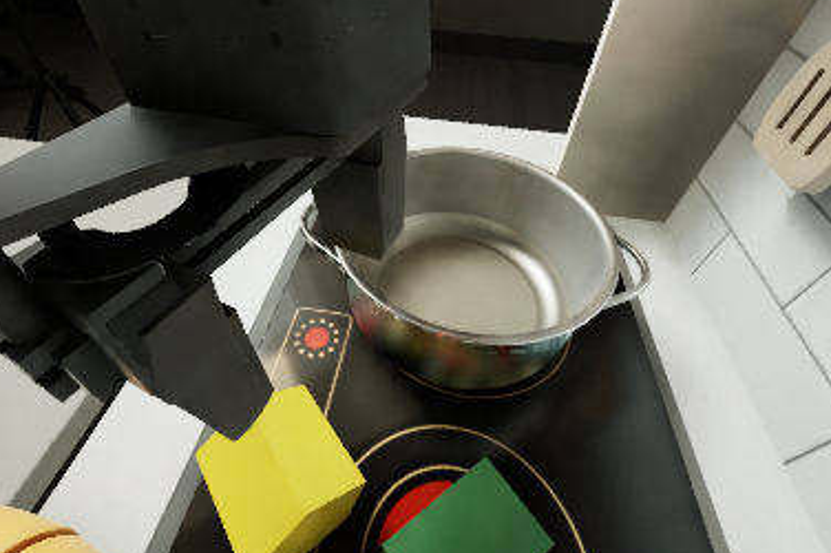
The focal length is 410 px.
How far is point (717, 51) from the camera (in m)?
0.20
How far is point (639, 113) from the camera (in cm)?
22.4
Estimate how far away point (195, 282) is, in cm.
6.2
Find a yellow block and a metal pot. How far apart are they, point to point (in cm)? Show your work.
Yellow block: pixel (279, 514), depth ≈ 11.4 cm
Metal pot: pixel (480, 306), depth ≈ 20.9 cm
Offset across the image ≈ 8.7 cm
Depth offset = 20.9 - 11.4 = 9.5 cm
Straight-line distance = sqrt(offset across the image^2 + depth offset^2) = sqrt(8.7^2 + 9.5^2) = 12.9 cm
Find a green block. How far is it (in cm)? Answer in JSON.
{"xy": [485, 525], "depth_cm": 11.2}
